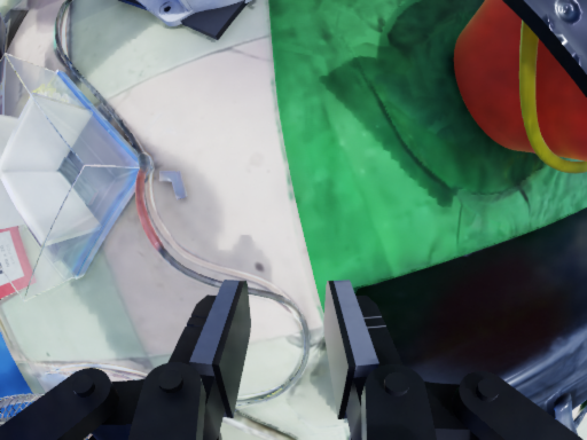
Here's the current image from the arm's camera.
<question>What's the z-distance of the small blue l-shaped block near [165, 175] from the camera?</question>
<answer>26 cm</answer>
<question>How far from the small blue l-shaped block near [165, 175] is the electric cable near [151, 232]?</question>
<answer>7 cm</answer>
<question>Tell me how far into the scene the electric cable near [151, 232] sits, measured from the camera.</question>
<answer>20 cm</answer>
